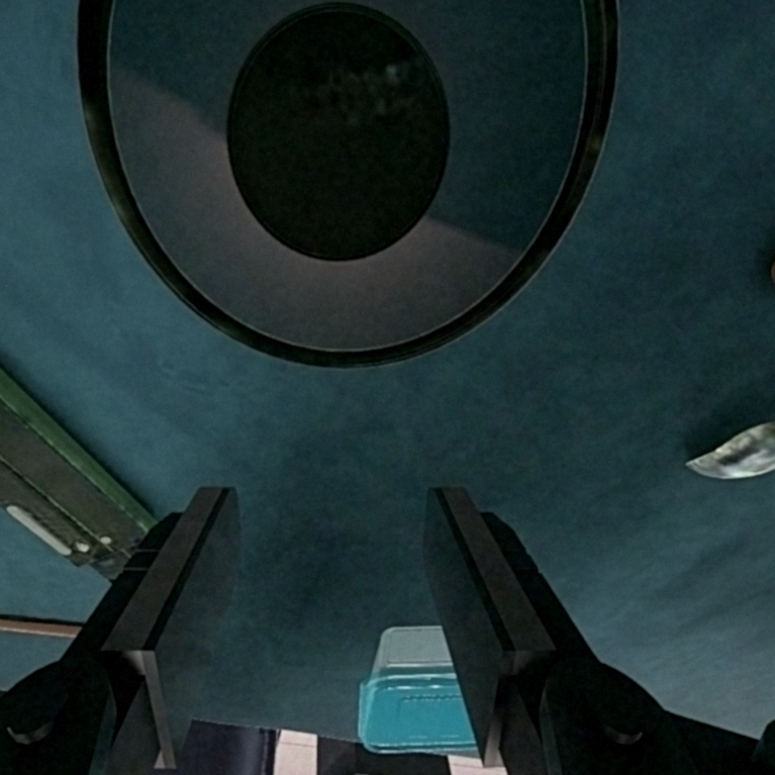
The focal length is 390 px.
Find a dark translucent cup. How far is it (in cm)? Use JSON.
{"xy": [421, 18], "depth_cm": 11.4}
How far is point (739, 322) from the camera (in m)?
0.187
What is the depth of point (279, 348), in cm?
8.4
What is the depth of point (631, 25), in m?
0.132
